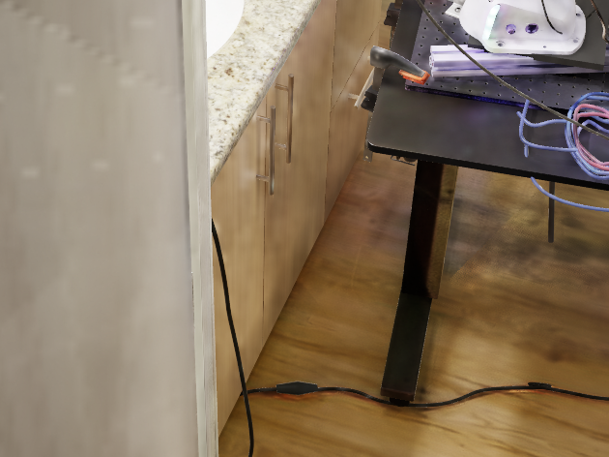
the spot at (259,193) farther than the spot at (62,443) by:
0.74 metres.
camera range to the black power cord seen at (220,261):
2.20 metres.
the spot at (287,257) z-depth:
2.95 metres.
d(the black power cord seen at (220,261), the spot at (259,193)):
0.41 metres.
